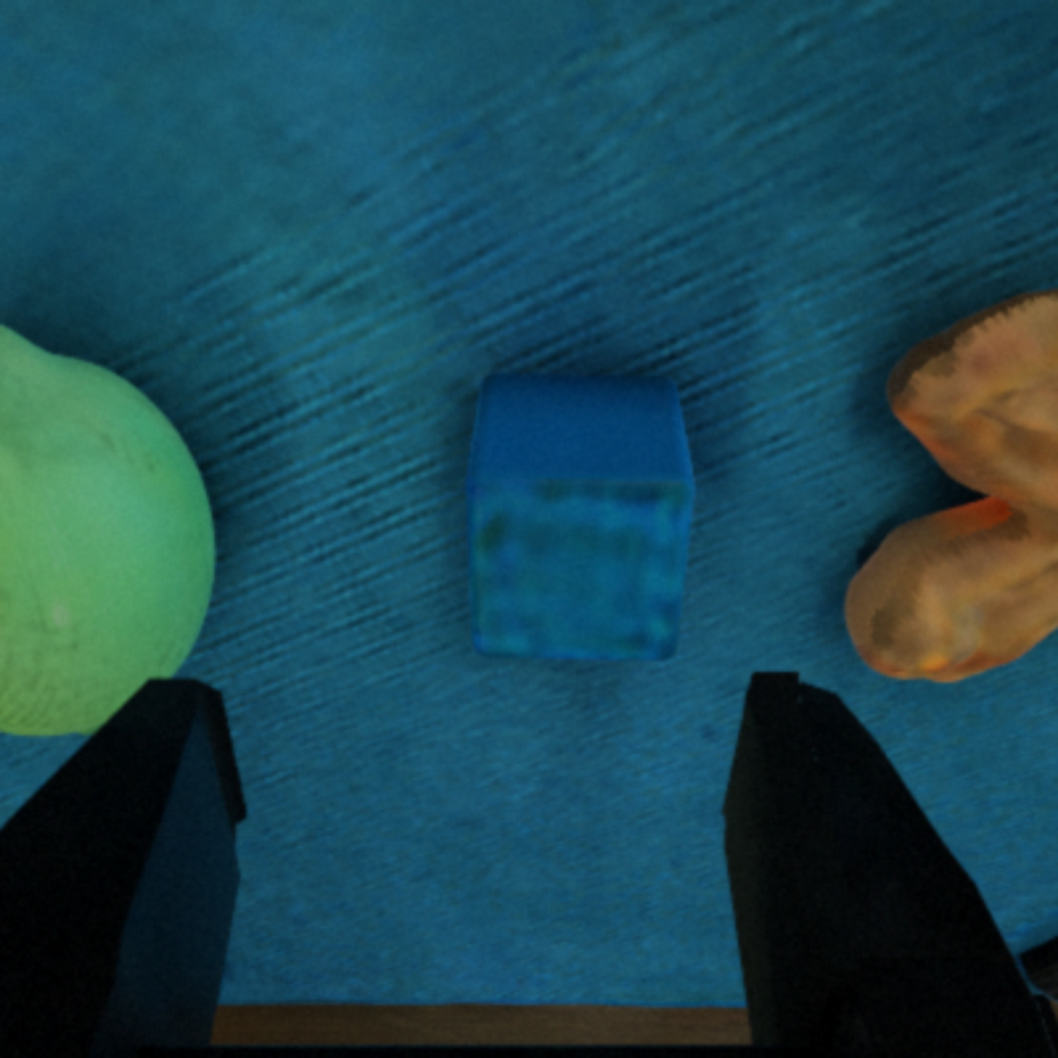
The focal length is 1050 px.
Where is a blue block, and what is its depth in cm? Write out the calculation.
Location: (614, 569)
Edge pixels: (576, 658), (583, 375)
Apparent span = √((583 − 576)² + (658 − 375)²) = 283 px
Real span ≈ 3.9 cm
Depth = focal length × real span / apparent span = 1050 × 3.9 / 283 = 14.5 cm
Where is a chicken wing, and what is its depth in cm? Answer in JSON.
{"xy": [966, 596], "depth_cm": 15.3}
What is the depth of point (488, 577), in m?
0.135
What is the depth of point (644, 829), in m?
0.207
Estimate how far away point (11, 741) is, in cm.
19.6
